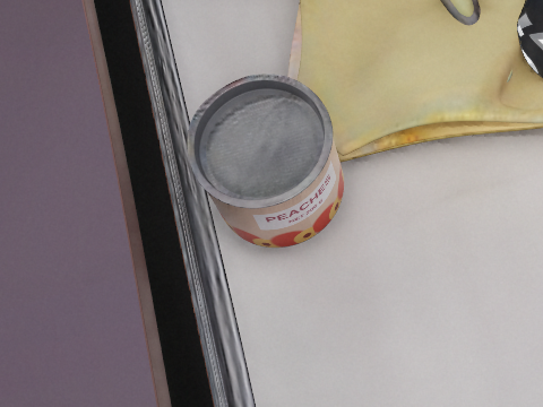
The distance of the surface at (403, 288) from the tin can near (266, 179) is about 8 cm.
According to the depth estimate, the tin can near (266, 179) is 52 cm from the camera.
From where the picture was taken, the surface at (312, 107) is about 53 cm away.
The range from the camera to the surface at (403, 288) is 54 cm.
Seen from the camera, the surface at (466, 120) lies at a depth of 55 cm.
